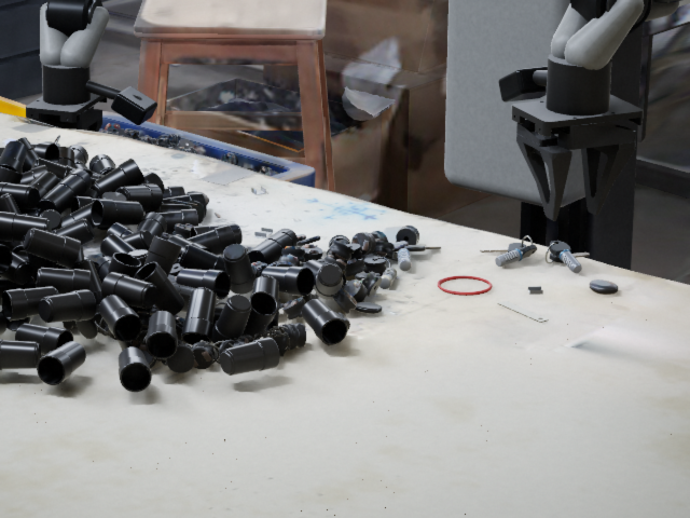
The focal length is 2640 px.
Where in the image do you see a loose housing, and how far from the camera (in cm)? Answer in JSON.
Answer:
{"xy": [325, 282], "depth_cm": 226.2}

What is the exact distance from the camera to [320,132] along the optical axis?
4.335 metres

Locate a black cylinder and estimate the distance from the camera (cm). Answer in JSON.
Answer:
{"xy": [123, 285], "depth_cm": 216.5}

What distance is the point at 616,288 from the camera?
2.334 m

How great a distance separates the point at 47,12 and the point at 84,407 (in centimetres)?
114.0

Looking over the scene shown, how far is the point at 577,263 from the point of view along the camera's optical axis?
238.1cm

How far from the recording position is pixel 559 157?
2311 mm

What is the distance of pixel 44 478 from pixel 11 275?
336mm

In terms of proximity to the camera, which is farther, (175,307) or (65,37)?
(65,37)

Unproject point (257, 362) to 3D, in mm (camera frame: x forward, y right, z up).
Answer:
(2111, -70, -82)

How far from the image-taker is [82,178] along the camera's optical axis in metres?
2.486

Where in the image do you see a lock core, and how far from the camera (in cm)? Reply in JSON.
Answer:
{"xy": [561, 249], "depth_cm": 240.1}

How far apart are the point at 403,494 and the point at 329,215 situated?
2.175 feet

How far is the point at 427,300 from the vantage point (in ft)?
7.602

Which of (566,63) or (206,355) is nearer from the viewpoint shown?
(206,355)

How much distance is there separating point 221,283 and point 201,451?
0.325m

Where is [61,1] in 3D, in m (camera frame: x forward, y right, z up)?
(3.125, -0.336, 0.305)

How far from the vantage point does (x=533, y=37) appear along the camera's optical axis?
295.2cm

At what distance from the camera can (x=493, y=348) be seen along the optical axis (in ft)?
7.242

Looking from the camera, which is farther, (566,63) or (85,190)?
(85,190)

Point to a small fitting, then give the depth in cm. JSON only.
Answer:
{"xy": [368, 242], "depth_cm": 239.1}
